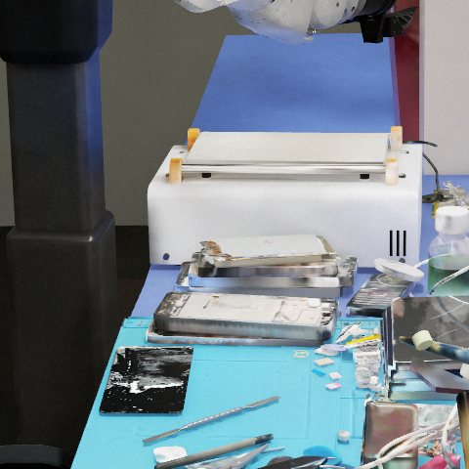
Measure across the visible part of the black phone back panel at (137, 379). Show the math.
True size ≈ 7.3 cm
Endpoints: (107, 379), (188, 379)
Size in pixels = 188 - 107 = 81 px
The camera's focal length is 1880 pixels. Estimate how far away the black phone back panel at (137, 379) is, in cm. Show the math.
Distance = focal length * true size / size in pixels = 1880 * 7.3 / 81 = 169.4 cm
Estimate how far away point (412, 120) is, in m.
2.454
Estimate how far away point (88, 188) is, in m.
2.331
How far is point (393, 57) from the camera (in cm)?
246.9
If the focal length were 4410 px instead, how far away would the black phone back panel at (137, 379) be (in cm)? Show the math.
Distance = focal length * true size / size in pixels = 4410 * 7.3 / 81 = 397.4 cm
